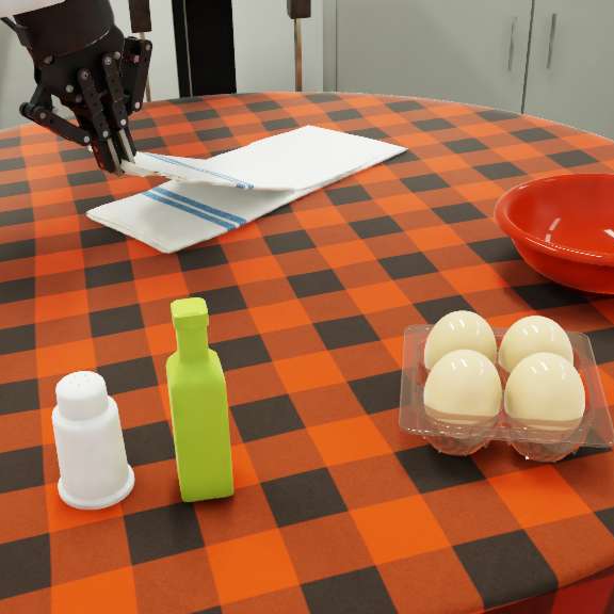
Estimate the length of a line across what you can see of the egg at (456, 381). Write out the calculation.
Real span ~ 4.1 cm
Edges: (426, 379), (500, 384)
Span in the image = sqrt((500 - 426)**2 + (384 - 379)**2) = 74 px
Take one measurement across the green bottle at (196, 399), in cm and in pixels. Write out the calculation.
Real span ~ 3.0 cm
Edges: (169, 402), (226, 396)
Span in the image = sqrt((226 - 169)**2 + (402 - 396)**2) = 57 px
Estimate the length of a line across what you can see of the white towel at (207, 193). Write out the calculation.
Real span ~ 28.1 cm
Edges: (86, 212), (360, 171)
Span in the image = sqrt((360 - 86)**2 + (212 - 171)**2) = 277 px
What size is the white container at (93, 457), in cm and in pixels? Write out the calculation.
Real span ~ 7.9 cm
Edges: (86, 370), (98, 509)
Span in the image = sqrt((98 - 86)**2 + (509 - 370)**2) = 140 px
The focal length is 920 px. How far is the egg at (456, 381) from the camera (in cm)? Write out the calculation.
Depth = focal length * real span / span in the image = 920 * 4.1 / 74 = 51.0 cm
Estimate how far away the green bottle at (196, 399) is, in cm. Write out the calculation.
Depth = focal length * real span / span in the image = 920 * 3.0 / 57 = 48.4 cm
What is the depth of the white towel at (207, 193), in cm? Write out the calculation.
Depth = focal length * real span / span in the image = 920 * 28.1 / 277 = 93.3 cm
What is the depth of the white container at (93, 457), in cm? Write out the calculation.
Depth = focal length * real span / span in the image = 920 * 7.9 / 140 = 51.9 cm
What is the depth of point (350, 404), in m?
0.588
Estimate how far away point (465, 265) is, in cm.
74.5
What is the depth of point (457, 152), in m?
0.972
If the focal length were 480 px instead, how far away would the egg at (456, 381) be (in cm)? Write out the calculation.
Depth = focal length * real span / span in the image = 480 * 4.1 / 74 = 26.6 cm
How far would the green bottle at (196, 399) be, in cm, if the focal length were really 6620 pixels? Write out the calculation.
Depth = focal length * real span / span in the image = 6620 * 3.0 / 57 = 348.4 cm
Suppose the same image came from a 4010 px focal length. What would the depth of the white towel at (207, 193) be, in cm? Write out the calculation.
Depth = focal length * real span / span in the image = 4010 * 28.1 / 277 = 406.8 cm
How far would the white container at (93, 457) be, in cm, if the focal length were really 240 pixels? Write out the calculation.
Depth = focal length * real span / span in the image = 240 * 7.9 / 140 = 13.5 cm
